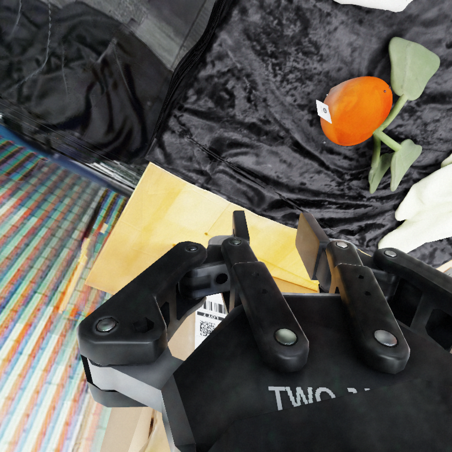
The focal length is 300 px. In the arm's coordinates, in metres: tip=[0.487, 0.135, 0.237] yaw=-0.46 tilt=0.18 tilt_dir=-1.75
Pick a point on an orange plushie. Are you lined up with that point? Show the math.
Orange plushie: pixel (351, 119)
Going straight down, the gripper lands at: (235, 110)
Gap right in the image ≈ 0.126 m
Gap up in the image ≈ 0.010 m, ignoring height (the point only appears below the landing spot because of the viewpoint)
Image right, in the arm's axes = (cos(yaw), sin(yaw)) = (cos(-0.46), sin(-0.46)) = (0.896, -0.444)
Image up, in the arm's axes = (-sin(yaw), cos(yaw)) = (0.444, 0.896)
Move = gap right × image right + gap up × image up = 0.126 × (0.896, -0.444) + 0.010 × (0.444, 0.896) = (0.117, -0.047) m
Target = tip + move = (0.487, 0.135) + (0.117, -0.047) = (0.604, 0.088) m
Distance to move = √(0.117² + (-0.047)²) = 0.126 m
Lined up (within 0.02 m)? 0.126 ≥ 0.02, so no
